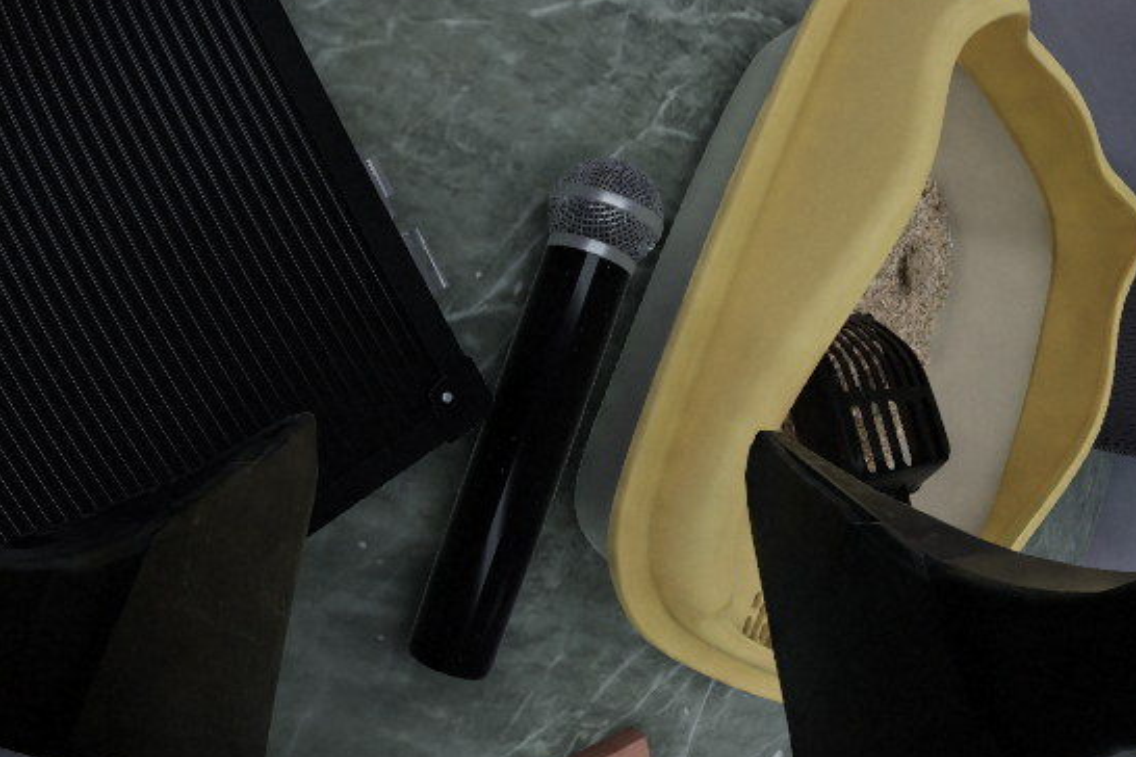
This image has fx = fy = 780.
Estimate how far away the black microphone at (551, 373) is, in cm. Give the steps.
Real size ≈ 22.4 cm
Edges: (451, 675), (623, 160)
Apparent size = √((623 - 451)² + (675 - 160)²) = 543 px
Distance from the camera = focal length · real size / apparent size = 780 · 22.4 / 543 = 32.2 cm
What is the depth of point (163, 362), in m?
0.22
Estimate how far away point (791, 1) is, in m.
0.42
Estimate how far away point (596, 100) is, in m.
0.36
